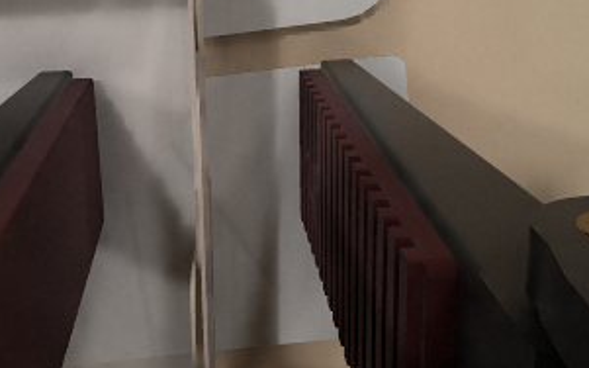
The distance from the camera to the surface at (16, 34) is 4.8 inches.
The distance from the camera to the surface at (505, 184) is 2.9 inches.
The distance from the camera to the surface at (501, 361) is 2.0 inches.
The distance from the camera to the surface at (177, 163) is 5.1 inches.
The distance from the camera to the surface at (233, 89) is 5.0 inches.
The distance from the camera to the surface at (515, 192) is 2.8 inches.
